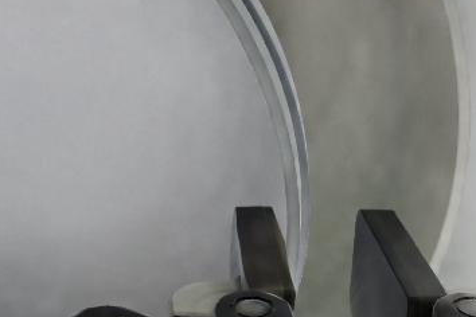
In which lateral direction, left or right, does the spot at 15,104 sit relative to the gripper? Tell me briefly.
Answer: I'm going with left.
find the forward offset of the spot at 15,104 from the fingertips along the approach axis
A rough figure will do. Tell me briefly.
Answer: Something like 0.10 metres.
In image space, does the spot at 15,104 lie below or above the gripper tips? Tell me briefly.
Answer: The spot at 15,104 appears above the gripper tips in the picture.
